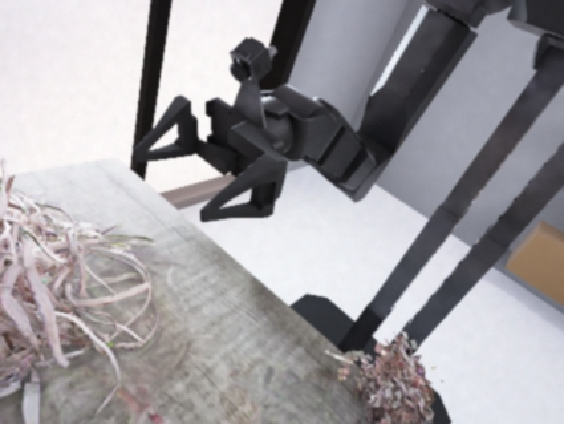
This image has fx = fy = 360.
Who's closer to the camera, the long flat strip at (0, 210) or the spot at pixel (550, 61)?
The long flat strip at (0, 210).
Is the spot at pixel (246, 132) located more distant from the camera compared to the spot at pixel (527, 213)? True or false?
False.
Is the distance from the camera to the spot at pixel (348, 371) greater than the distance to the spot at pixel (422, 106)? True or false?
False.
